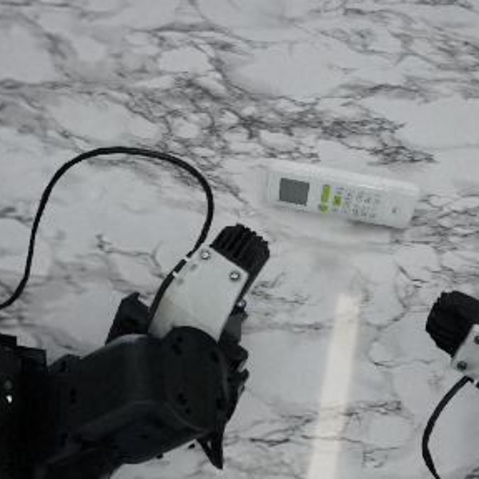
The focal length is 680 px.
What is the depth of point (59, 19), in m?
0.747
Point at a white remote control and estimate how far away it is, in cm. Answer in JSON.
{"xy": [300, 185], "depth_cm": 61.3}
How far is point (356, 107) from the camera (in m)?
0.723
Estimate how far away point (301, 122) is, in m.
0.704
